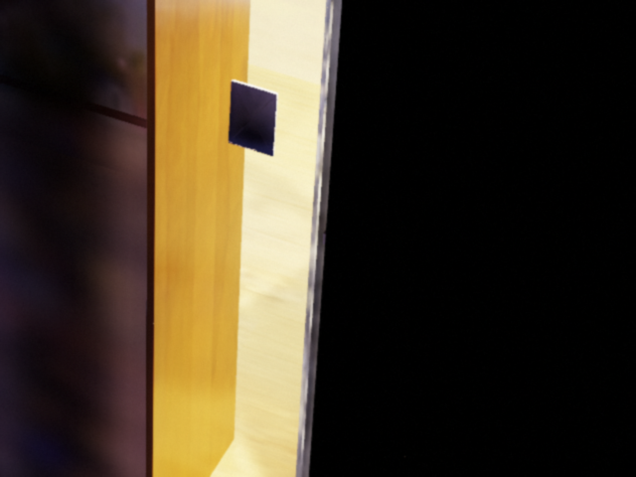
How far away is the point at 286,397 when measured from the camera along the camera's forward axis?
505.2 cm

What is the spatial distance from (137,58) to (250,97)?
0.21 metres

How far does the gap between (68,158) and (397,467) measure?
77.2 cm

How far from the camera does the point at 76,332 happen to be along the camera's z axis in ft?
14.27

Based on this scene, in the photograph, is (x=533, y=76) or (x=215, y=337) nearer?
(x=533, y=76)

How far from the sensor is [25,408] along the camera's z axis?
4542mm

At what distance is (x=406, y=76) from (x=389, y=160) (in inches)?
6.69

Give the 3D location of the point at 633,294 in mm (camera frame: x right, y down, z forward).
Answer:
(483, 86, 3671)

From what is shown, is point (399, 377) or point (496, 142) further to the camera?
point (399, 377)

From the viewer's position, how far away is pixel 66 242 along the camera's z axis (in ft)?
13.84

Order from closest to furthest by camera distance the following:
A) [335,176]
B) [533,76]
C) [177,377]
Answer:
[533,76], [335,176], [177,377]

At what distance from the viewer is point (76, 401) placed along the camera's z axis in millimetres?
4469

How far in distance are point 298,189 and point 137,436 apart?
124.6 centimetres

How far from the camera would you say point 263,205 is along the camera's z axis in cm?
552.1

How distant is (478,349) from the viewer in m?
3.87

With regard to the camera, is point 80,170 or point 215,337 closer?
point 80,170

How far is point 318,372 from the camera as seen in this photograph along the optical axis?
405.0cm

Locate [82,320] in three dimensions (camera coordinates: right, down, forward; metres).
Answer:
(-0.423, 0.148, 4.323)

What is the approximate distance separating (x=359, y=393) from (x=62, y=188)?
62.5 centimetres

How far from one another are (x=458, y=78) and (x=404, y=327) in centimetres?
52.7

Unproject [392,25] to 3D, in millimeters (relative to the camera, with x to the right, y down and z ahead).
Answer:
(109, -314, 3538)

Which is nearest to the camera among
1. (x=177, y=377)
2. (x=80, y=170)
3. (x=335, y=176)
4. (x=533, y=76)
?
(x=533, y=76)

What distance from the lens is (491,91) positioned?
354.1 centimetres
